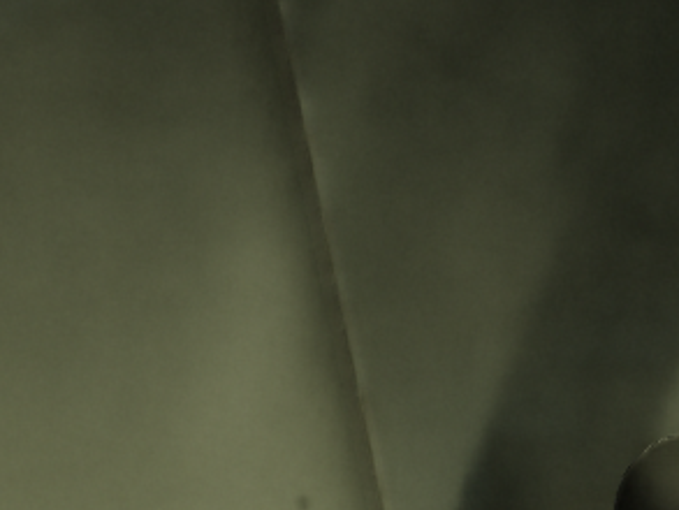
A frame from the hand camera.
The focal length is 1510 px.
1. I need to know if the spot at (293,476) is closer than 11cm to the camera.
No
2. How far is the spot at (677,246) from where the picture was taken (centimeters)? Round it. Number only.
15
3. How far does the spot at (293,506) lie from the point of view of this shot (centimeters)? Round it. Number only.
17
4. How far into the scene is the spot at (8,45), counting from the camera (centimeters)? Round it. Number only.
17
